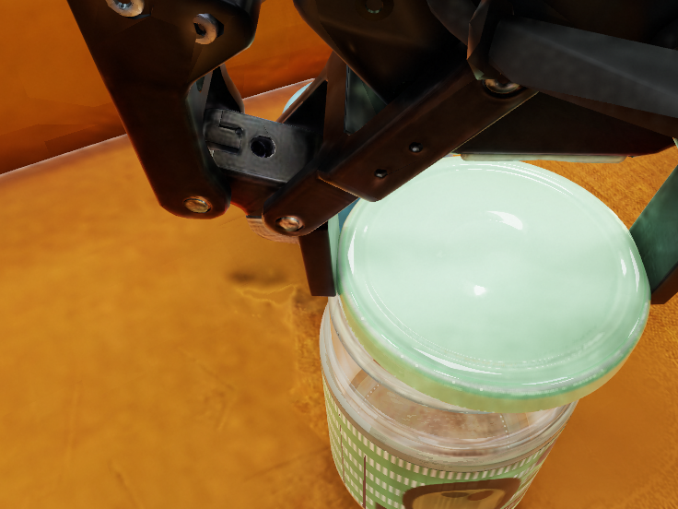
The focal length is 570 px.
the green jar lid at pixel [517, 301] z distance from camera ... 14.3 cm
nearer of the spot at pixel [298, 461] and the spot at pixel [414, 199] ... the spot at pixel [414, 199]
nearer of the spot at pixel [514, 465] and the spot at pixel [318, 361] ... the spot at pixel [514, 465]
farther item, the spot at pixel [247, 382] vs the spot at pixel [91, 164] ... the spot at pixel [91, 164]
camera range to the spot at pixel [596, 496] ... 22.7 cm
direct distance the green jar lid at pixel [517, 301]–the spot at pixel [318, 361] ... 14.7 cm
